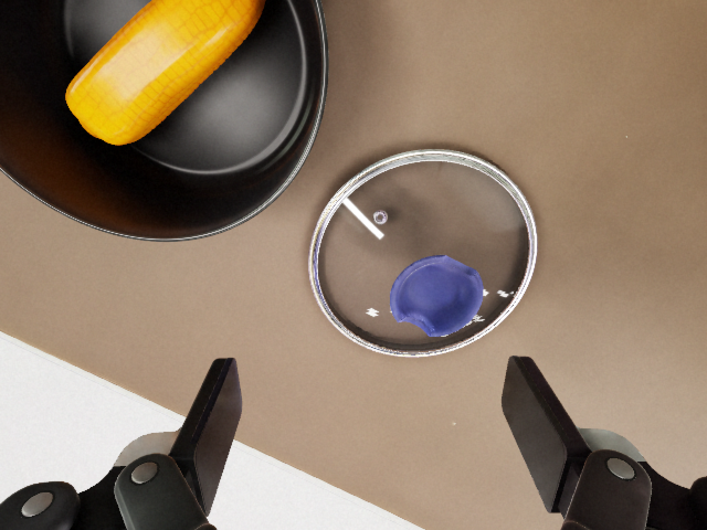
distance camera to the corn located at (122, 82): 21.6 cm
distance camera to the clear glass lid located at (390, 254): 28.4 cm
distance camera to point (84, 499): 8.5 cm
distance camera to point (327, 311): 31.9 cm
